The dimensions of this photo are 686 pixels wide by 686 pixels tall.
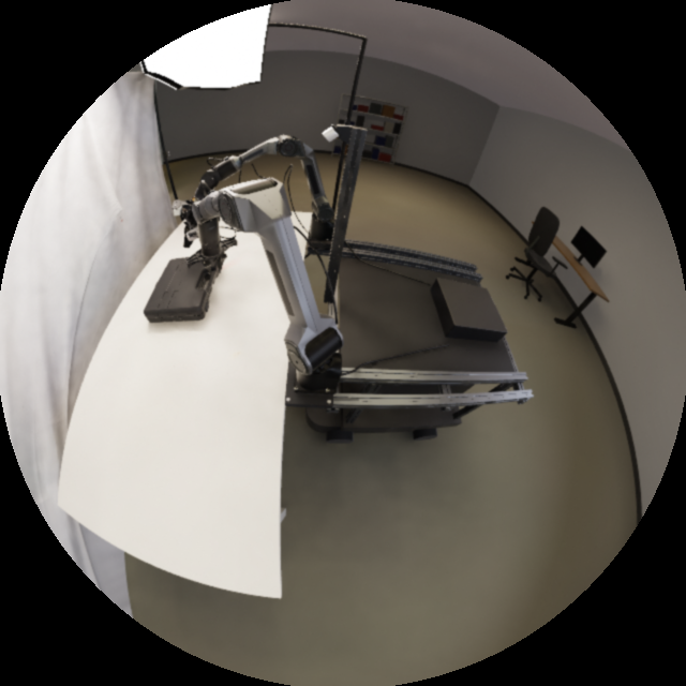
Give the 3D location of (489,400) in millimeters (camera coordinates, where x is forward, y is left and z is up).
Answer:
(625, -450, -176)

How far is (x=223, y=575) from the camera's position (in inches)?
10.91

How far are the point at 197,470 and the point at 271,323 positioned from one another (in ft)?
1.417

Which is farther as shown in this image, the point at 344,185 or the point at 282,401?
the point at 282,401

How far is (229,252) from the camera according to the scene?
0.813 m

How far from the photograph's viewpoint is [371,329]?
0.730 metres

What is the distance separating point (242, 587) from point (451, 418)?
115.4 centimetres

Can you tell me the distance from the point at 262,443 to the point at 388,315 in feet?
1.781

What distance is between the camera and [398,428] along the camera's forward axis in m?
1.064

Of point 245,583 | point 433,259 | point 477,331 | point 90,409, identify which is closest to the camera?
point 245,583

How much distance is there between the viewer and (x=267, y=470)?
437mm

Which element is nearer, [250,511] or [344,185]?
[250,511]

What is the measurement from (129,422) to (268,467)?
39.2 cm

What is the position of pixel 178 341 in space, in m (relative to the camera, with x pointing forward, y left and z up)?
(0.568, 0.467, 0.005)

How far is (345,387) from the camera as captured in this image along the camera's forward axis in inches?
44.73

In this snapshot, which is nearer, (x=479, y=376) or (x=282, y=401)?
(x=282, y=401)

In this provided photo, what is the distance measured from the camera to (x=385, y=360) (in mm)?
676

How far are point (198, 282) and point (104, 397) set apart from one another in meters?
0.461

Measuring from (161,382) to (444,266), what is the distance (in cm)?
113.8

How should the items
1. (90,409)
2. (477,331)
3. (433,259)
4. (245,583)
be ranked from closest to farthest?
(245,583), (90,409), (477,331), (433,259)

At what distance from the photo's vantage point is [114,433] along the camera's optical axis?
38.1cm

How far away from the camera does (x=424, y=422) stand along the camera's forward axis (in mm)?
1089

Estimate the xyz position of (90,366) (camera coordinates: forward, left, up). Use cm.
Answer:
(45.2, 80.5, -7.3)
